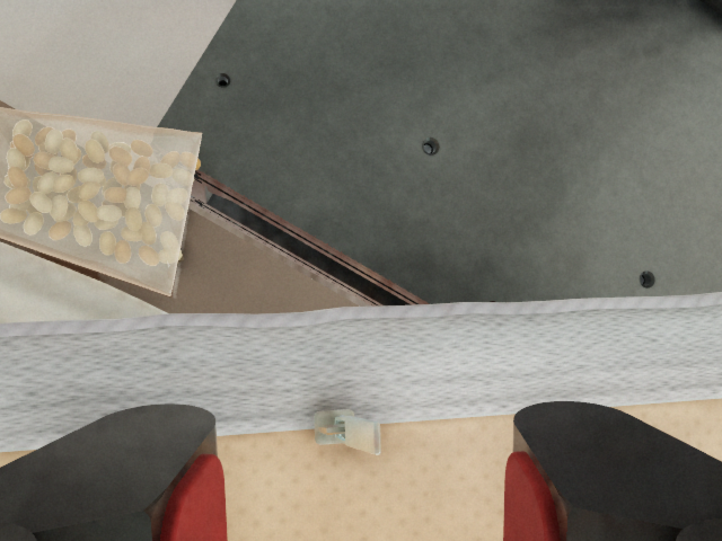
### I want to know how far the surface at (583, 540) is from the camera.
11.9 cm

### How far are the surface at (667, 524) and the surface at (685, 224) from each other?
49.9 cm

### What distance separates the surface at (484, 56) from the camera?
54.7 cm

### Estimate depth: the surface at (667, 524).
11.3 cm

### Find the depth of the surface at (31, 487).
12.9 cm

